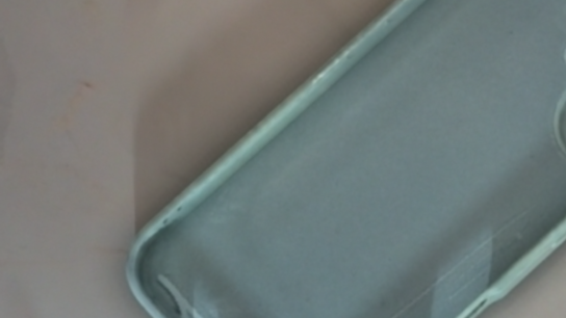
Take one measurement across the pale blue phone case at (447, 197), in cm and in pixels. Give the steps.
Real size ≈ 7.6 cm
Endpoints: (325, 62), (521, 279)
Apparent size = √((521 - 325)² + (279 - 62)²) = 292 px
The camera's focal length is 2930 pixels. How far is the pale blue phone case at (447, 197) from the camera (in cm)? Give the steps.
Depth = focal length · real size / apparent size = 2930 · 7.6 / 292 = 76.3 cm
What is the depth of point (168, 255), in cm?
74.8
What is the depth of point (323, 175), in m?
0.751
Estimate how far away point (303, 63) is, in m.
0.764
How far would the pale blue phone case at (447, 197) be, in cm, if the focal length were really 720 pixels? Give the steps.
Depth = focal length · real size / apparent size = 720 · 7.6 / 292 = 18.7 cm
